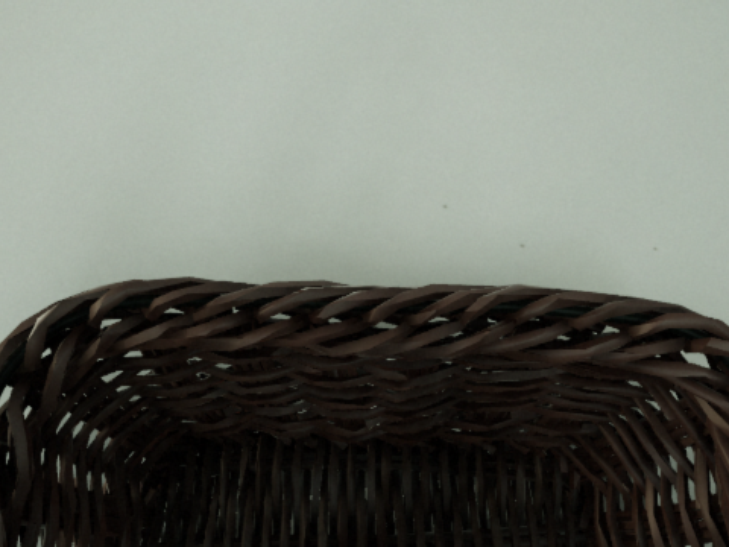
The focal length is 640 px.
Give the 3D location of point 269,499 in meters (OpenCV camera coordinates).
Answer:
(-0.029, 0.068, 0.196)

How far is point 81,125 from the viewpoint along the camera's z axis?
0.25 metres

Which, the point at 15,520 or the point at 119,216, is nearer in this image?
the point at 15,520

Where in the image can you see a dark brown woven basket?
(325, 411)

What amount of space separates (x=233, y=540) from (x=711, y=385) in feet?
0.45

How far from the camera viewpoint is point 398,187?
239 millimetres

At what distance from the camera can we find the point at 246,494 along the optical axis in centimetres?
19.7

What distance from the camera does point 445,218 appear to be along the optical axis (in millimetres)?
235

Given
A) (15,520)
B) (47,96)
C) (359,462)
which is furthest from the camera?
(47,96)

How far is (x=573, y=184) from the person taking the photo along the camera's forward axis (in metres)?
0.24

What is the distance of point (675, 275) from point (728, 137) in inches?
2.43

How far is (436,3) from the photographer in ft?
0.86

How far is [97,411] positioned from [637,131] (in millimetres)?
210

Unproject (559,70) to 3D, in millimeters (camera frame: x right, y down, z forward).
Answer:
(77, -80, 252)

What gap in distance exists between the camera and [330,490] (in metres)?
0.20

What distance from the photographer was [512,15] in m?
0.26

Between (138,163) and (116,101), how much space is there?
29mm

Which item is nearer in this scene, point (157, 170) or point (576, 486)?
point (576, 486)
